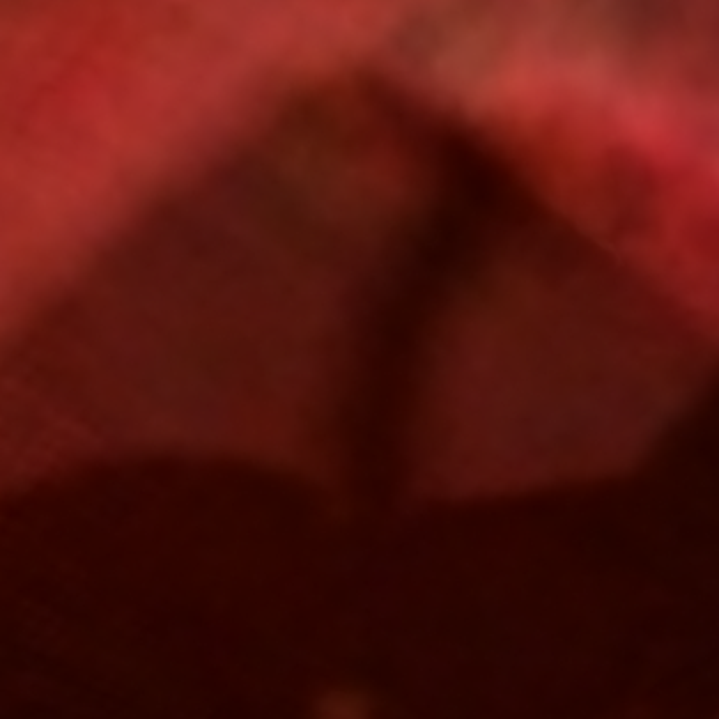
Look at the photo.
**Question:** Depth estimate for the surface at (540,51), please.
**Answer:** 3.5 inches.

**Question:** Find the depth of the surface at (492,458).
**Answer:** 3.9 inches.

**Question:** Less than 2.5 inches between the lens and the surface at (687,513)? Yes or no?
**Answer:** No.

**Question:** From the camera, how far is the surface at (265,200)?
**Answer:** 3.6 inches.

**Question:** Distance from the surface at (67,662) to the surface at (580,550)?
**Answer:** 1.7 inches.

